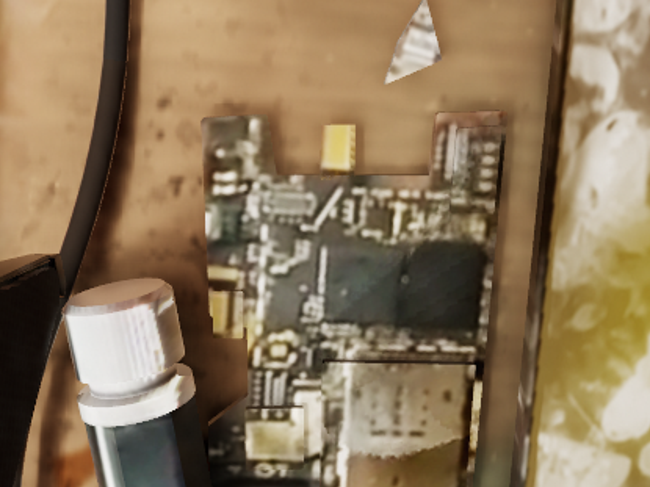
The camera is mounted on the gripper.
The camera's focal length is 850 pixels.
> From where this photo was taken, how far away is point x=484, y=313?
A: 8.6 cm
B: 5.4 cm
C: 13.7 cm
C: 13.7 cm
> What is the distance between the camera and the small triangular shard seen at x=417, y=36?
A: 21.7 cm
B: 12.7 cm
B: 12.7 cm
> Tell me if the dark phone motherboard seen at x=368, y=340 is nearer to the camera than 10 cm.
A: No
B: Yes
A: No
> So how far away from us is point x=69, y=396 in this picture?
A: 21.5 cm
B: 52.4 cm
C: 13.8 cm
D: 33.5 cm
C: 13.8 cm
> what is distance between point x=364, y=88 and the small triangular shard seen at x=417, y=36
1.1 cm
